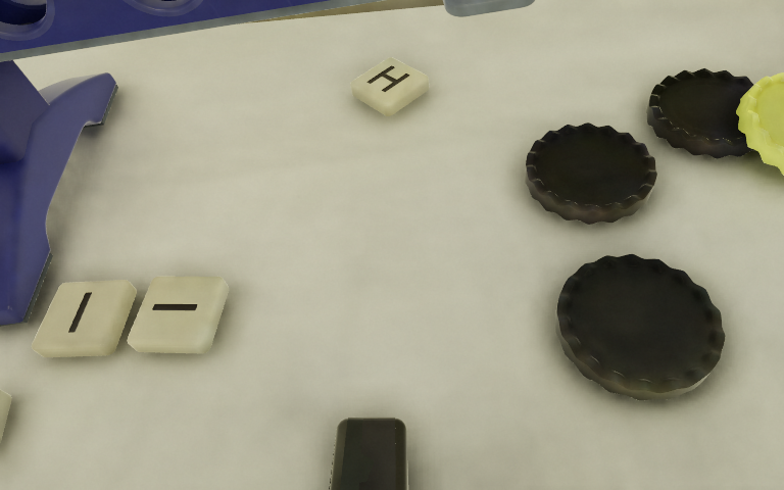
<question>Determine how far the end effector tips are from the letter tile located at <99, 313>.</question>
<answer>7.7 centimeters</answer>
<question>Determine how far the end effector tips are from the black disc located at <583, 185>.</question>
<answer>8.4 centimeters</answer>
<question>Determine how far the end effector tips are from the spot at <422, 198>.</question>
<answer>7.2 centimeters</answer>
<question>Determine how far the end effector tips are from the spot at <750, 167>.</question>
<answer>12.1 centimeters</answer>
